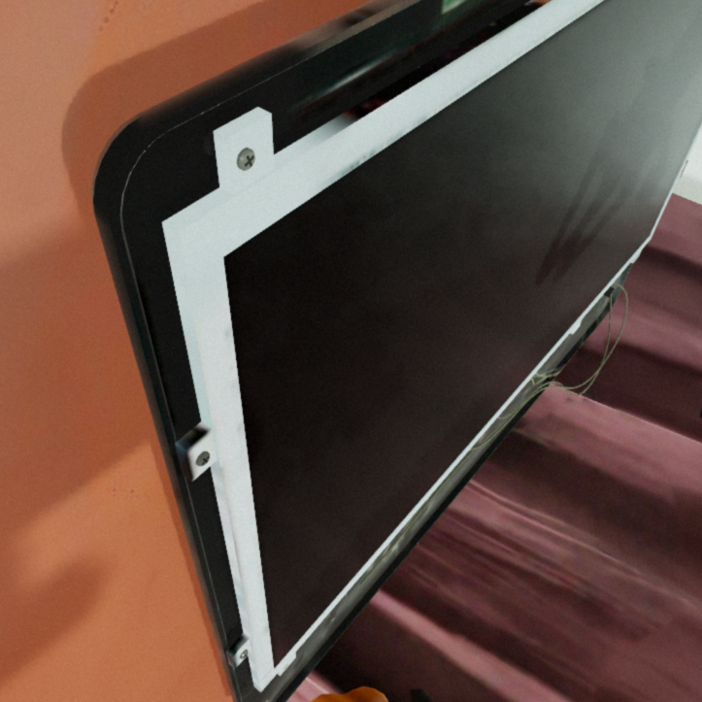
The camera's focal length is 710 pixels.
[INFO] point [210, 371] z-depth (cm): 16.5
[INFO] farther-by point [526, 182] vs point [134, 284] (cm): 13.6
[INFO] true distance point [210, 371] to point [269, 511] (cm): 8.4
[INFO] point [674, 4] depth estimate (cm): 31.5
